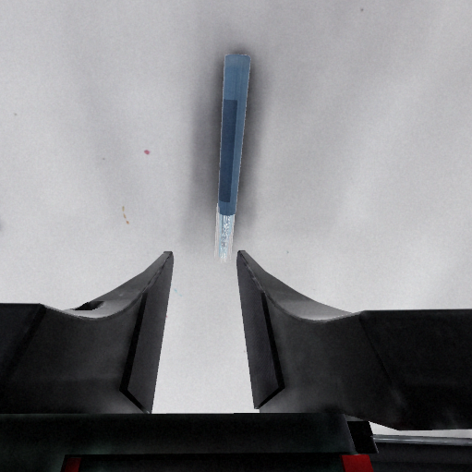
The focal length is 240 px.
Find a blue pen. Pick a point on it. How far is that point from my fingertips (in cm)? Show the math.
Where the fingertips would meet: at (204, 248), depth ≈ 14.2 cm
Blue pen: at (240, 75), depth ≈ 10.6 cm
Ahead = object depth − fingertip depth = 10.6 − 14.2 = -3.6 cm
Right of the fingertips ≈ 1.7 cm
Down from the fingertips ≈ -8.1 cm
Distance = √(ahead² + right² + down²) = √((-3.6)² + 1.7² + (-8.1)²) = 9.0 cm
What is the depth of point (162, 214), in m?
0.154
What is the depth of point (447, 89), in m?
0.117
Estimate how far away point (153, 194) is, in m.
0.147
